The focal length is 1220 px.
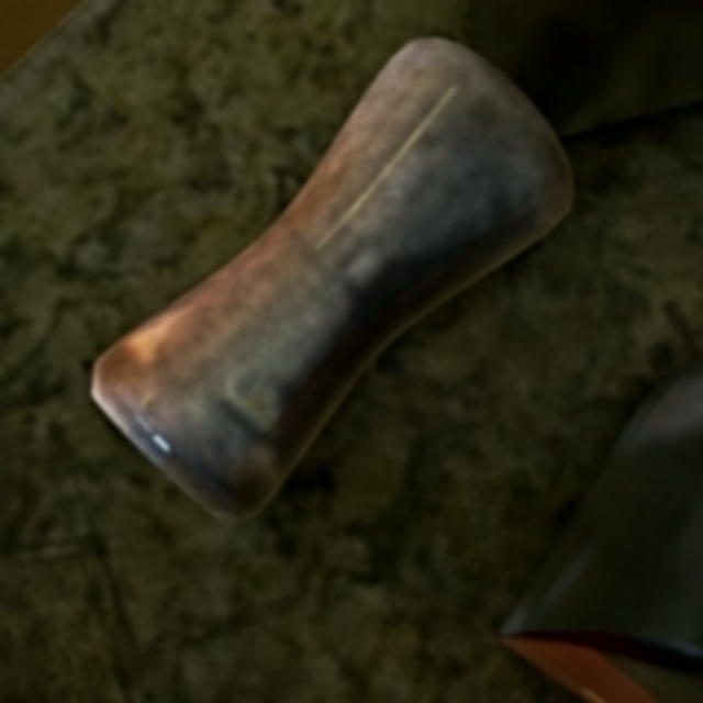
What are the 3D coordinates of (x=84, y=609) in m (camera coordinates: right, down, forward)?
(-0.070, 0.067, 0.319)

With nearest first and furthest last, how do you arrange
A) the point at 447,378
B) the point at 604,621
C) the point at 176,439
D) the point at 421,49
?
the point at 604,621
the point at 176,439
the point at 421,49
the point at 447,378

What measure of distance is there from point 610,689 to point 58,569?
14.5cm

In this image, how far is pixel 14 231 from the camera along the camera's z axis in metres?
0.332

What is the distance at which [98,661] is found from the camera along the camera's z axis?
0.317 metres

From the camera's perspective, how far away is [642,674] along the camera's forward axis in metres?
0.208

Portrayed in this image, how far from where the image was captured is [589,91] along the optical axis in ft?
1.003

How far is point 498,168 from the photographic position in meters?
0.270

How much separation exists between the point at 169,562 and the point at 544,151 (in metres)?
0.144

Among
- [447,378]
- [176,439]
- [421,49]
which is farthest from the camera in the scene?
[447,378]

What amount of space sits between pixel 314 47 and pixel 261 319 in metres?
0.110

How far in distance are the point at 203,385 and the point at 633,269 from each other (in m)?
0.139

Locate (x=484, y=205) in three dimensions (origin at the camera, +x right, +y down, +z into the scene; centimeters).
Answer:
(3.0, -3.3, 27.4)

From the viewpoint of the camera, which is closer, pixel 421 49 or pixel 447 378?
pixel 421 49

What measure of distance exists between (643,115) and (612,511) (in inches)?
4.90

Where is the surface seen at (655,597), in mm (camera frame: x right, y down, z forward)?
(52, 42, 211)

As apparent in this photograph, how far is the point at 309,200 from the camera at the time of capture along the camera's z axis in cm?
28.3

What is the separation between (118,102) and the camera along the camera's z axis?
0.339 m

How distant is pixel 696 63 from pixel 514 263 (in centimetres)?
7.1

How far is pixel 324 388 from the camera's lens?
10.95 inches

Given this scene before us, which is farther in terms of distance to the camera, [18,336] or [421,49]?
[18,336]

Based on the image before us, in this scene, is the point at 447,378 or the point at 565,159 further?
the point at 447,378

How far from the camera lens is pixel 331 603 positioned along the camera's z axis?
32.3cm
